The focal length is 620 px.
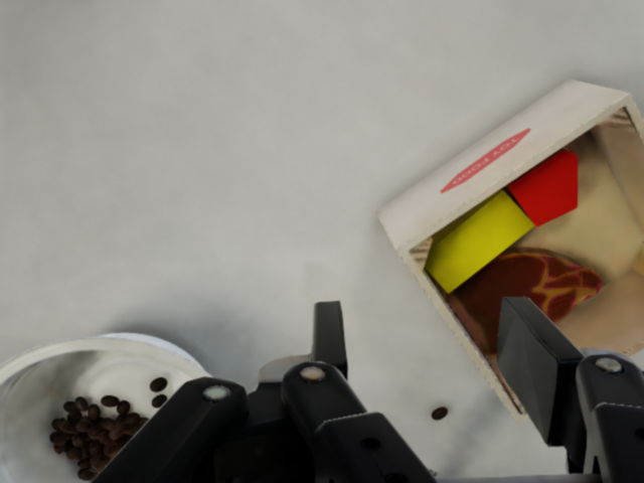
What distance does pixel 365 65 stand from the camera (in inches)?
13.17

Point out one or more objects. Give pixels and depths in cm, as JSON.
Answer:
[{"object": "coffee beans", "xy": [133, 420], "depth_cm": 38.8}]

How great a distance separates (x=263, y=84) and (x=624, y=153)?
19.5cm

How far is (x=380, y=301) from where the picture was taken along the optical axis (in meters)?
0.384

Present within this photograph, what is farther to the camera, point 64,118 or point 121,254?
point 121,254

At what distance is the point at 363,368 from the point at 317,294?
2.43 inches

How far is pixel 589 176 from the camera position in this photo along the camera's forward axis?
0.362m

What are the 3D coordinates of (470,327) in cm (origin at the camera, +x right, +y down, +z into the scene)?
(9.1, 5.2, 37.7)

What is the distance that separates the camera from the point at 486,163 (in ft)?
1.053

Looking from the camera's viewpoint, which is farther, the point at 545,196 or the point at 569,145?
the point at 569,145

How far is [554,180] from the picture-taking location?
1.047 feet

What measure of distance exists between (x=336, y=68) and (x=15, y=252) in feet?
0.687

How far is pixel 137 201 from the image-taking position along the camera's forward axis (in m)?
0.350

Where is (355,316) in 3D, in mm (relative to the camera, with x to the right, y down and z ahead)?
(21, 47, 386)

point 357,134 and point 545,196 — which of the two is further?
point 357,134

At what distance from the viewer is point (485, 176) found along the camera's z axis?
310mm

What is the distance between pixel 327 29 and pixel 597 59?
0.151m

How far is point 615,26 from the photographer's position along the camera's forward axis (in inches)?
13.32
